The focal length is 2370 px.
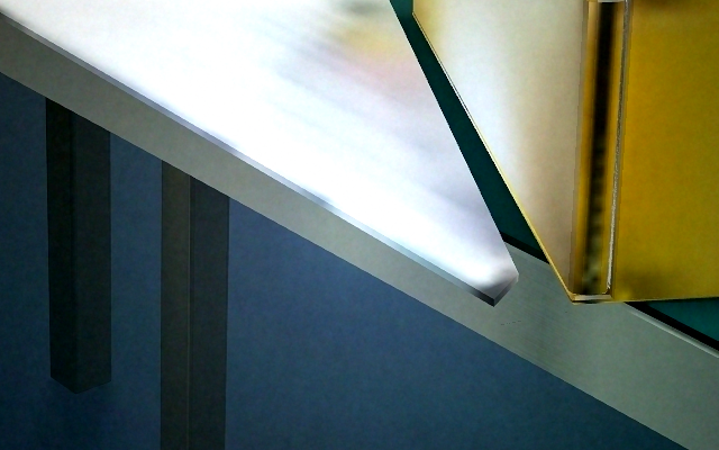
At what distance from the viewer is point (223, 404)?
6.359 feet

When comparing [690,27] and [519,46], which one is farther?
[519,46]

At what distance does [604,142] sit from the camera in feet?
1.517

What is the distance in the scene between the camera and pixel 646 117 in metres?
0.461

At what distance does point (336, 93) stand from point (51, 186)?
1.448 m

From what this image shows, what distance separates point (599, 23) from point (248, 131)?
0.380ft

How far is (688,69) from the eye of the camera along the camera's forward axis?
0.459 meters

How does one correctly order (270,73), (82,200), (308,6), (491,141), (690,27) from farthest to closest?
(82,200)
(308,6)
(270,73)
(491,141)
(690,27)

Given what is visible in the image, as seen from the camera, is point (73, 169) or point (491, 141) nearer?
point (491, 141)

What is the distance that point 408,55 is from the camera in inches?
22.98

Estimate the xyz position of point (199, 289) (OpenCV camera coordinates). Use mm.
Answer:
(-126, 51, 1874)

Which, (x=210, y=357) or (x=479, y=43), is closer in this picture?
(x=479, y=43)

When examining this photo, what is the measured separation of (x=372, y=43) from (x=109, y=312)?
1470 mm

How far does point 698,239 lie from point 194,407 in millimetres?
1465

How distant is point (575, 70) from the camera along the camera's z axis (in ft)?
1.511

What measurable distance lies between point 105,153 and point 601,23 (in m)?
1.541

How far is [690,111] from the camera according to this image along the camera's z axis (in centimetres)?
46.2

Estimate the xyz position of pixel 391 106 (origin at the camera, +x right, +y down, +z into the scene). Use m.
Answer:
(0.007, -0.028, 0.556)

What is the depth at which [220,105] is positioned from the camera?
0.555 metres

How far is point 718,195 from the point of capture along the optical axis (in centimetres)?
47.1

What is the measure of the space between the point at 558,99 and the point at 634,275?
38 millimetres

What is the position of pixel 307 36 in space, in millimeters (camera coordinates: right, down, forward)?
(-13, -47, 593)

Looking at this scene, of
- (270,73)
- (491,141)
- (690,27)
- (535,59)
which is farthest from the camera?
(270,73)
